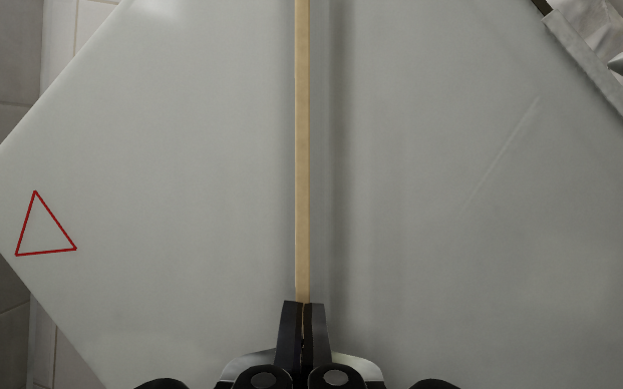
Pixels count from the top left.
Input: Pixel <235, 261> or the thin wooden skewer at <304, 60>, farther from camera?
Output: pixel <235, 261>
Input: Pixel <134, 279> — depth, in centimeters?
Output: 14.5 cm.
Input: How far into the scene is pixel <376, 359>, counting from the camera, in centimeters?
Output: Roughly 12.9 cm from the viewpoint.
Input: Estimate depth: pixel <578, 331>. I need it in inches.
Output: About 4.5 in from the camera.
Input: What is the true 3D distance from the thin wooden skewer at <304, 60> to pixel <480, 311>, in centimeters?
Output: Straight line: 9.9 cm.
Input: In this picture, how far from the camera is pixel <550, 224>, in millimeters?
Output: Estimated at 112 mm.
